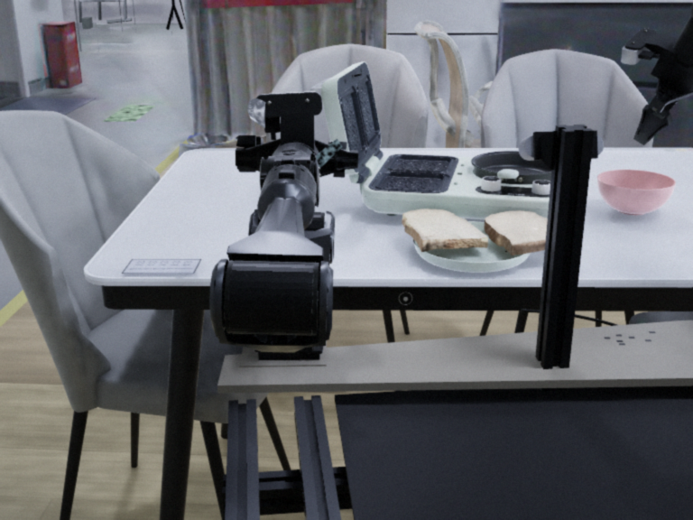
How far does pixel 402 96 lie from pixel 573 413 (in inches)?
63.56

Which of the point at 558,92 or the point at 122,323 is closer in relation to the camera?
the point at 122,323

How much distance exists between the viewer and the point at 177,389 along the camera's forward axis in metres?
1.336

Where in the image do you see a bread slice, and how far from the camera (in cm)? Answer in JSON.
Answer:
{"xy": [452, 228], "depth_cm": 126.0}

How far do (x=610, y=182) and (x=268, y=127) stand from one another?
764mm

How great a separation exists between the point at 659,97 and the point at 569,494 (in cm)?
71.8

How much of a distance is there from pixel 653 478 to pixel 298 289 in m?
0.410

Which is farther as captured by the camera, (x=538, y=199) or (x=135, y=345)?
(x=135, y=345)

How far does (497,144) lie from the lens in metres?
2.241

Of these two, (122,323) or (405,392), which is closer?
(405,392)

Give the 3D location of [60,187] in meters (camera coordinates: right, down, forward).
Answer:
(-0.573, -0.145, 1.637)

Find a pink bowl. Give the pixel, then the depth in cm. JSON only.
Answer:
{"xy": [623, 185], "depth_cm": 149.5}

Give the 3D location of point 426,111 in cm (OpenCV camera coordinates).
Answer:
(22.3, -41.5, 228.9)

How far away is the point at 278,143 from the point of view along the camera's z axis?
1.017 metres

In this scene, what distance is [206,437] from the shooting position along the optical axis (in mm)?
1523

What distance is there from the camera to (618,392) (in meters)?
0.939

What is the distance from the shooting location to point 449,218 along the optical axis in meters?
1.302

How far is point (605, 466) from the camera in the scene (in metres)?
0.809

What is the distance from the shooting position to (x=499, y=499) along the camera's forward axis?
30.02 inches
